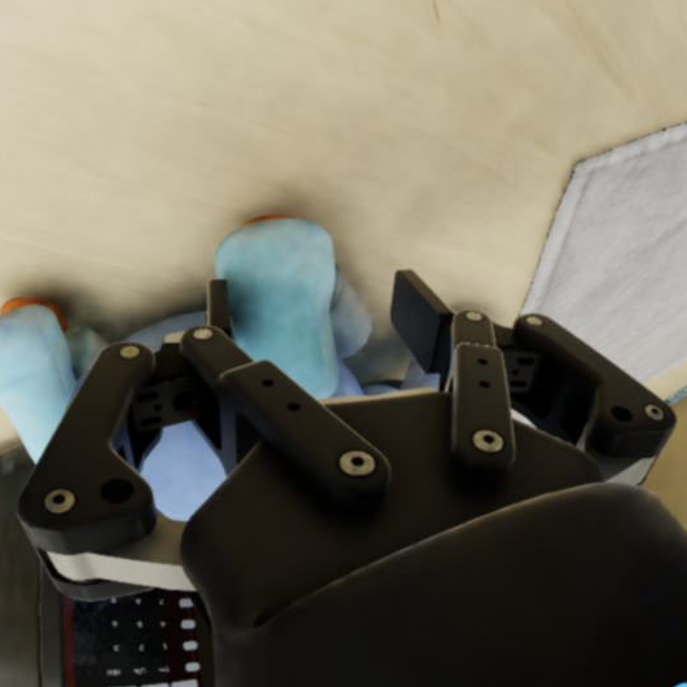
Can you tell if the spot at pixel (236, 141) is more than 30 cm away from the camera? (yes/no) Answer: no
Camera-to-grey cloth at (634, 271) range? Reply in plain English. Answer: The range from the camera to the grey cloth at (634, 271) is 28.6 cm.
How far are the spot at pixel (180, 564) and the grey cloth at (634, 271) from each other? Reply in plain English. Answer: The real-world distance between the spot at pixel (180, 564) and the grey cloth at (634, 271) is approximately 32.2 cm.
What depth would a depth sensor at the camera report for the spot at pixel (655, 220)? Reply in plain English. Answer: Seen from the camera, the spot at pixel (655, 220) lies at a depth of 24.2 cm.
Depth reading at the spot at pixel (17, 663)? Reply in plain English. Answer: From the look of it, the spot at pixel (17, 663) is 19.8 cm from the camera.
